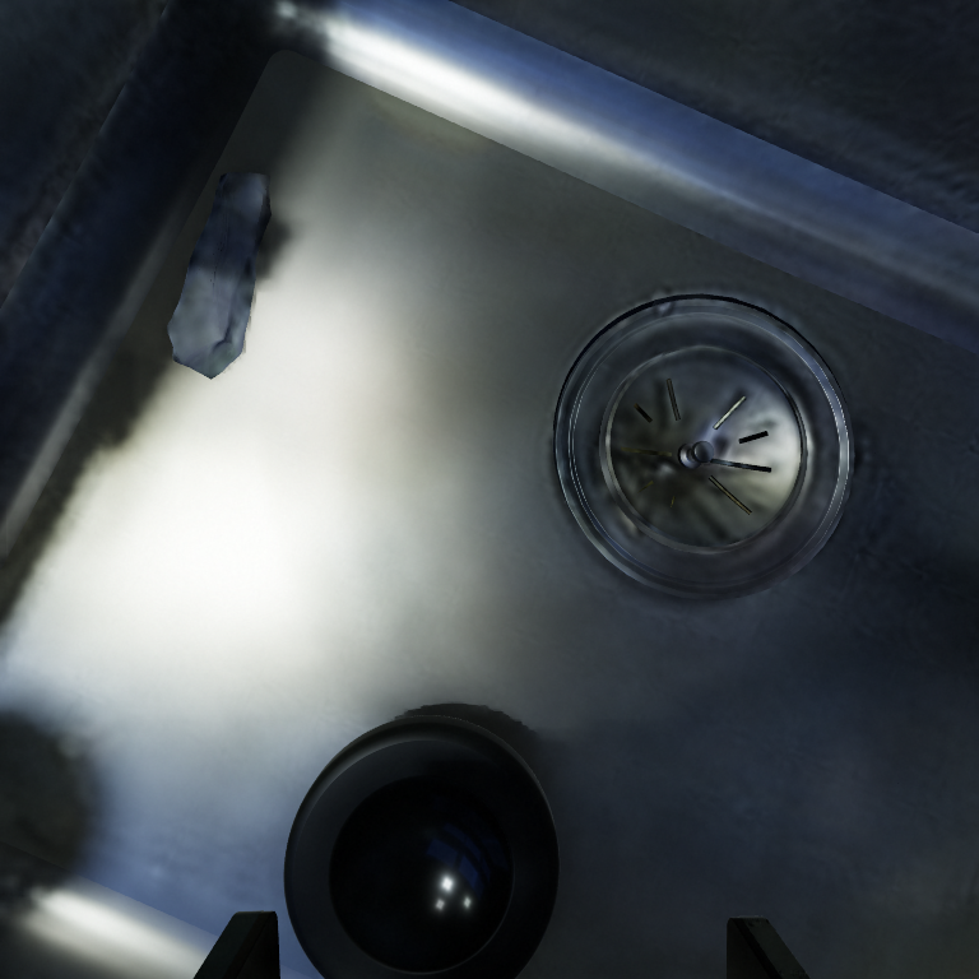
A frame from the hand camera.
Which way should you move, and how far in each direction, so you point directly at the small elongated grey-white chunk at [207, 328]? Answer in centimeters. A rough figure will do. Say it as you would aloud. Left eleven centimetres, up fifteen centimetres
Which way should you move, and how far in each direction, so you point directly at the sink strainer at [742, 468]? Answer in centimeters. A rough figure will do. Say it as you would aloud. Right ten centimetres, up ten centimetres
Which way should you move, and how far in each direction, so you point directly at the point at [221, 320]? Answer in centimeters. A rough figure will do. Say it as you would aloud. Left eleven centimetres, up sixteen centimetres
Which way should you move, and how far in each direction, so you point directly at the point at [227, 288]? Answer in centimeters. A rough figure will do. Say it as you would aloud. Left ten centimetres, up seventeen centimetres
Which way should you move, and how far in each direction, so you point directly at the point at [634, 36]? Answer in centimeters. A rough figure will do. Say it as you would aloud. Right five centimetres, up twenty-five centimetres
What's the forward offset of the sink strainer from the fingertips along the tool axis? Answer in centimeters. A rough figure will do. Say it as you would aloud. Eleven centimetres
